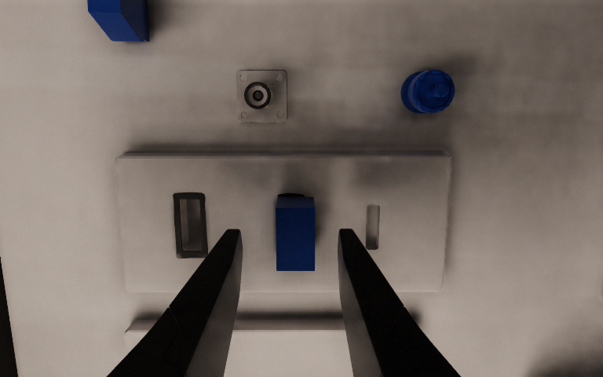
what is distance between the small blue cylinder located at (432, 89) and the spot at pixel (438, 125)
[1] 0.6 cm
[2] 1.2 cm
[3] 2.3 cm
3
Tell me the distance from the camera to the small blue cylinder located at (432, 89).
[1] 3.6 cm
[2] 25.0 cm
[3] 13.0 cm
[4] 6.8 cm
3
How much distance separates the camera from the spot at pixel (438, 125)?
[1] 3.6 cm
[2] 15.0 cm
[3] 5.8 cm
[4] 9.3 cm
2
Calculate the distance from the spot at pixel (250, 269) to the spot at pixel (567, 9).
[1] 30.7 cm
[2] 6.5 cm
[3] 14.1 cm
3
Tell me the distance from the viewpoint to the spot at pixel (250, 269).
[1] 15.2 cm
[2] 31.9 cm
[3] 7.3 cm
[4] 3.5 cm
1
